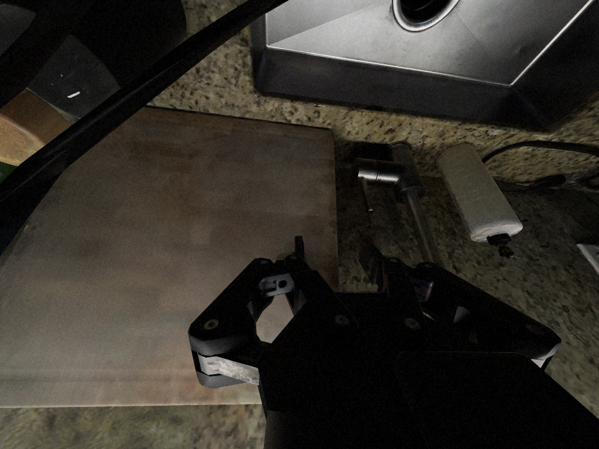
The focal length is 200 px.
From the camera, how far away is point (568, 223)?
0.42 m

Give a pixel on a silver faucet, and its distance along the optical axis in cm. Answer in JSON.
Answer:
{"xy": [426, 242], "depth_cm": 28.1}

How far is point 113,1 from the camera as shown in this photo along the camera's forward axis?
0.481ft

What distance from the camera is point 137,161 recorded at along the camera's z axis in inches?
10.86

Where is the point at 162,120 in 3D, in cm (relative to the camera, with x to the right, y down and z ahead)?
(-21.2, -16.1, 30.5)

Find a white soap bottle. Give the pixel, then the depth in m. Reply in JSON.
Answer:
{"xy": [481, 219], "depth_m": 0.298}

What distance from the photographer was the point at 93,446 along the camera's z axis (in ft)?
0.62

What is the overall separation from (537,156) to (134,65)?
2.114ft

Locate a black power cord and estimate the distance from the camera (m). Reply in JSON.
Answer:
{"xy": [507, 147], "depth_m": 0.365}

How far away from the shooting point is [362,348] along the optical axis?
0.07 m

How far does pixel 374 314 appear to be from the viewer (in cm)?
8.4

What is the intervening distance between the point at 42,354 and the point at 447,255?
53.4 cm

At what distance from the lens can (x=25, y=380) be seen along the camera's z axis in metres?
0.18

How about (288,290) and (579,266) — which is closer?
(288,290)

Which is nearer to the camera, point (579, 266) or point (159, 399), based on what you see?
point (159, 399)

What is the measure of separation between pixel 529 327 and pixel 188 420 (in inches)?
11.57

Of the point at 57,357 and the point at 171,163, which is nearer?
the point at 57,357

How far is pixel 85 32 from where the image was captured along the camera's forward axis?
126 millimetres

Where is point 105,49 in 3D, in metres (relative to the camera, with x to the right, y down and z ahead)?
(-0.132, -0.119, 0.134)

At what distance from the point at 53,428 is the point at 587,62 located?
0.84 metres
